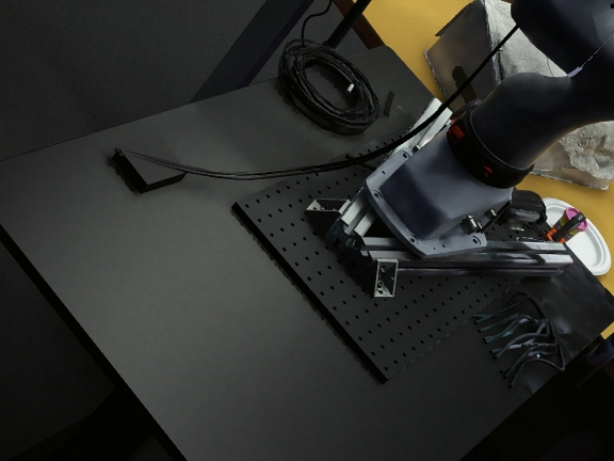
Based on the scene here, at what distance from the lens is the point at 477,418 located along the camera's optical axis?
1.779 meters

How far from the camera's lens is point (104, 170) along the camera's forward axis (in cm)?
165.7

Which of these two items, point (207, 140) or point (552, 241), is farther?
point (552, 241)

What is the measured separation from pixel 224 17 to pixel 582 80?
2074 mm

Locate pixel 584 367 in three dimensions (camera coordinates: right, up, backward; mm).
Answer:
(428, -211, -2069)

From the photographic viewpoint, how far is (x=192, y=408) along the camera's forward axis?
1485mm

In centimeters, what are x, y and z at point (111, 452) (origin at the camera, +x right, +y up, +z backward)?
(-23.5, -26.8, -161.0)

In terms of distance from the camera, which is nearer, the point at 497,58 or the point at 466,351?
the point at 466,351

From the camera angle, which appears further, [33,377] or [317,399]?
[33,377]

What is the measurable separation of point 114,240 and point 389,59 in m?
0.843

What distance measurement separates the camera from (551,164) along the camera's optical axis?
99.19 inches

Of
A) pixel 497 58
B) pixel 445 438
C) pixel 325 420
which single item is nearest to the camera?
pixel 325 420

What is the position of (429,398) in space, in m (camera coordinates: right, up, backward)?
(0.159, -0.219, -1.746)

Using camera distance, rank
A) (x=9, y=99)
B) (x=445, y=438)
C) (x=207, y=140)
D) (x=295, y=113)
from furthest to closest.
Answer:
(x=9, y=99), (x=295, y=113), (x=207, y=140), (x=445, y=438)

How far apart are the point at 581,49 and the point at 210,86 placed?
132.0cm

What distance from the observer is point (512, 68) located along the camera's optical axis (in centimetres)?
238.9

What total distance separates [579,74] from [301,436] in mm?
596

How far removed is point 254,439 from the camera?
1.511 meters

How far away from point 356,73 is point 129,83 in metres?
1.230

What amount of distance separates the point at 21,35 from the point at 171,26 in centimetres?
50.0

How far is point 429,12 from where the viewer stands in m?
2.705

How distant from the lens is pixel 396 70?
2.267 metres

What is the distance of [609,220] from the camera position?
8.465ft
